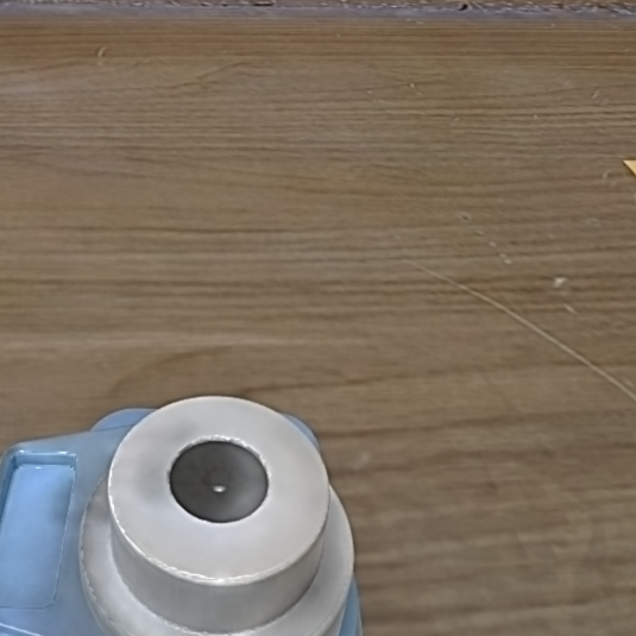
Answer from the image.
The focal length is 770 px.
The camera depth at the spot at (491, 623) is 174 millimetres.
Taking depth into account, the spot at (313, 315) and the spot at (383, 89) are 154 millimetres apart.
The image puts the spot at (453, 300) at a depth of 245 millimetres.
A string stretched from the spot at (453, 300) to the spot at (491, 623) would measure 98 millimetres.
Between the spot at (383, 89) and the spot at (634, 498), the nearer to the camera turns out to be the spot at (634, 498).
